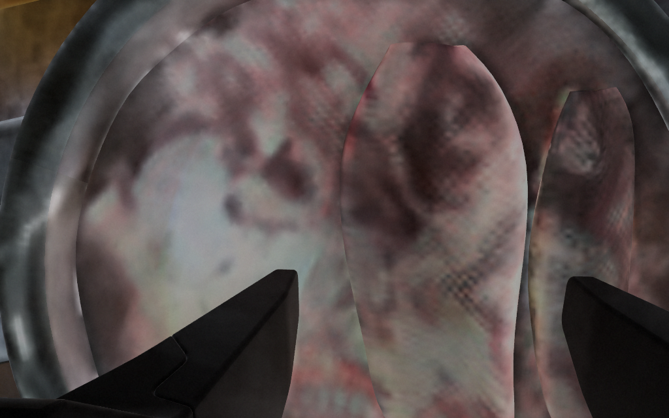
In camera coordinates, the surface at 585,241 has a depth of 121 millimetres.
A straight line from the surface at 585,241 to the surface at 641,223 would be 23 millimetres long.
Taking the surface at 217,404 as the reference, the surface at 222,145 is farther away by 71 millimetres.
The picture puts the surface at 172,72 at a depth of 141 millimetres.
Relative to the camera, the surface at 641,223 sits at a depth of 135 millimetres.
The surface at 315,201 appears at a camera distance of 139 millimetres.
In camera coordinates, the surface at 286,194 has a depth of 139 millimetres.
